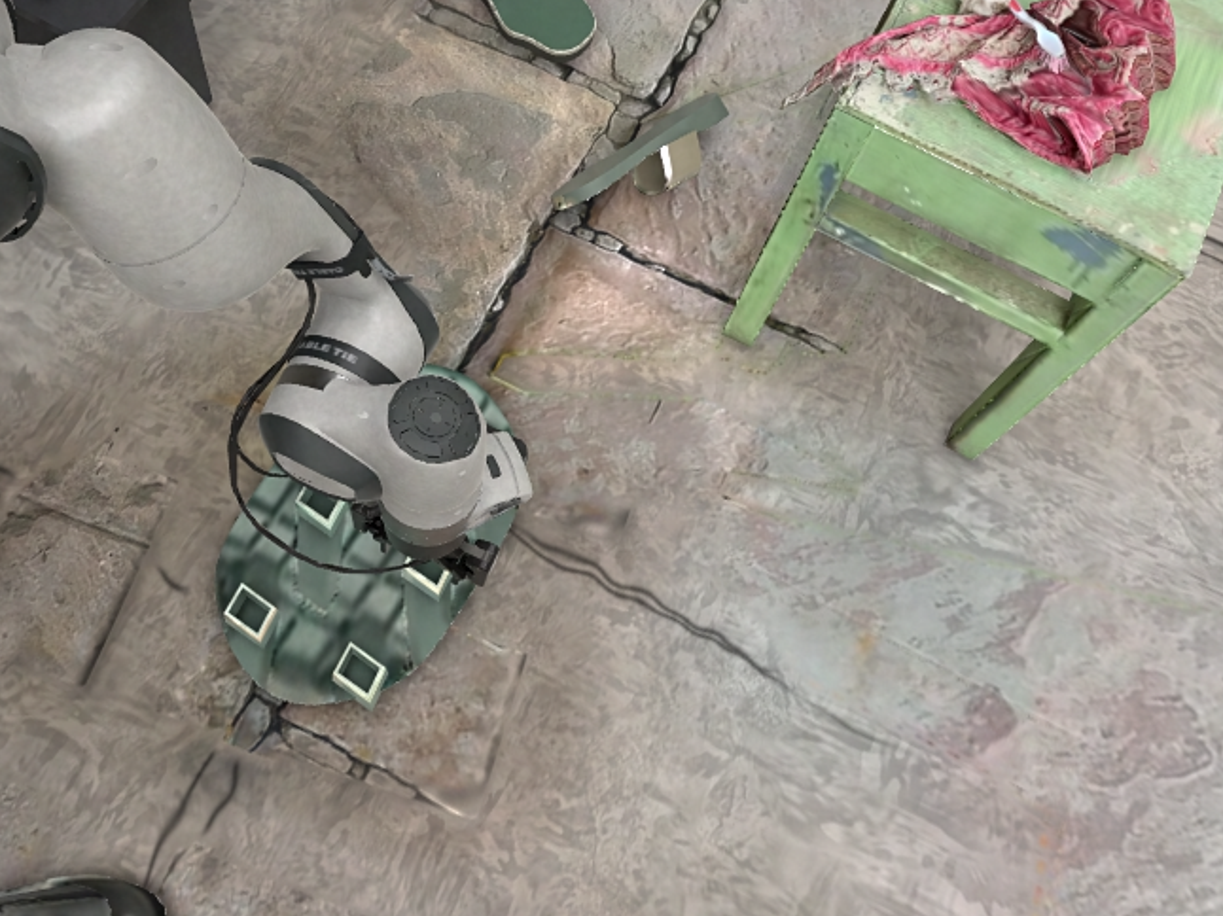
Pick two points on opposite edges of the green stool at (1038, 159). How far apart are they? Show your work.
True span ≈ 30.9 cm
Endpoints: (871, 75), (1202, 242)
Span in pixels = √((1202 − 871)² + (242 − 75)²) = 371 px
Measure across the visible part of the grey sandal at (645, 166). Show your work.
True span ≈ 7.3 cm
Endpoints: (630, 142), (663, 192)
Span in pixels = √((663 − 630)² + (192 − 142)²) = 60 px
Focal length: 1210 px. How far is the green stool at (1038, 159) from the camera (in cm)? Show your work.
Depth = focal length × true span / span in pixels = 1210 × 30.9 / 371 = 100.8 cm
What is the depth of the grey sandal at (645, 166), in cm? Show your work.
Depth = focal length × true span / span in pixels = 1210 × 7.3 / 60 = 147.2 cm
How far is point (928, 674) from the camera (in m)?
1.290
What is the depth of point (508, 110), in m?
1.512
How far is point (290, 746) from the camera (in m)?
1.194
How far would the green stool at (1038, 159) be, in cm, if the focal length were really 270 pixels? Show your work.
Depth = focal length × true span / span in pixels = 270 × 30.9 / 371 = 22.5 cm
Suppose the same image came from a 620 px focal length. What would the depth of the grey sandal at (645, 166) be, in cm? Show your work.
Depth = focal length × true span / span in pixels = 620 × 7.3 / 60 = 75.4 cm
